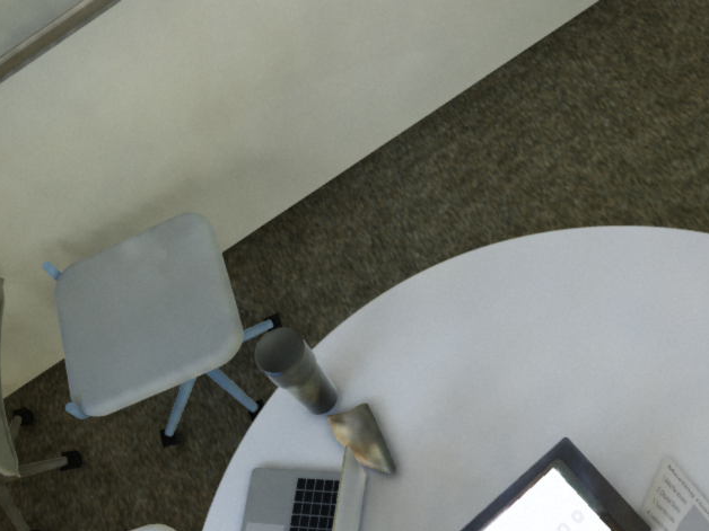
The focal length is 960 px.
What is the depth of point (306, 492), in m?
1.682
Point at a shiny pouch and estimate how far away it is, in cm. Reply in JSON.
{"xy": [376, 456], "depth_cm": 166.2}
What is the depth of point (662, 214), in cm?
253.2
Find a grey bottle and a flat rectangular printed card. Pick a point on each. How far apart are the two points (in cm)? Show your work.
Grey bottle: at (276, 348), depth ≈ 158.2 cm
Flat rectangular printed card: at (694, 529), depth ≈ 148.5 cm
Gap in the image plane ≈ 71.4 cm
Depth gap = 158.2 - 148.5 = 9.7 cm
Total distance = √(gap in the image plane² + depth gap²) = √(71.4² + 9.7²) = 72.1 cm
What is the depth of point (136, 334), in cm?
230.0
